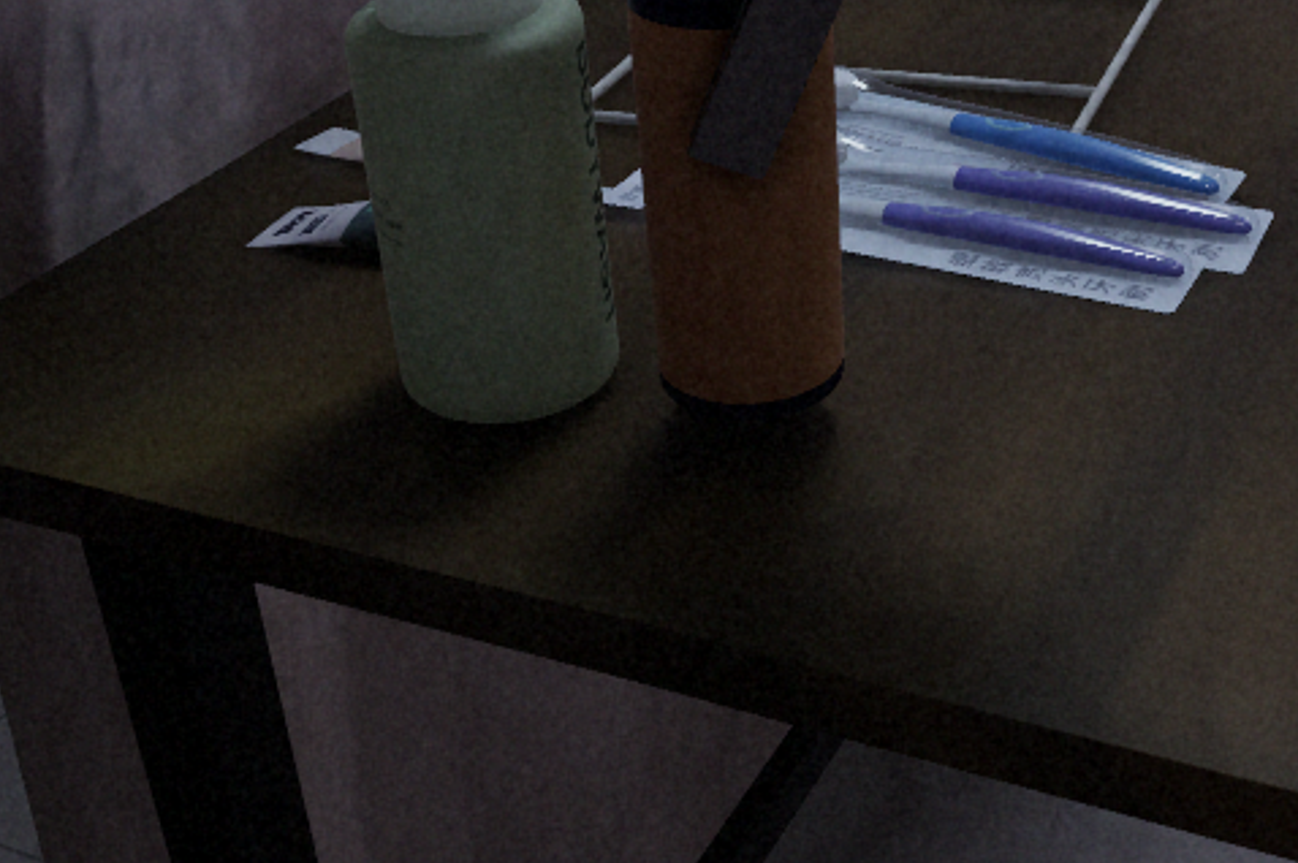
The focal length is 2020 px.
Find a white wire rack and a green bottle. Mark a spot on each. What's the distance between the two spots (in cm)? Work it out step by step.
White wire rack: at (1122, 55), depth: about 84.9 cm
Green bottle: at (490, 202), depth: about 58.7 cm
Gap in the image plane: about 24.7 cm
Depth gap = 84.9 - 58.7 = 26.2 cm
Distance = sqrt(gap in the image plane^2 + depth gap^2) = sqrt(24.7^2 + 26.2^2) = 36.0 cm
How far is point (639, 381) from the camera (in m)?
0.65
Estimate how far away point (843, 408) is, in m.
0.62
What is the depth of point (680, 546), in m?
0.57
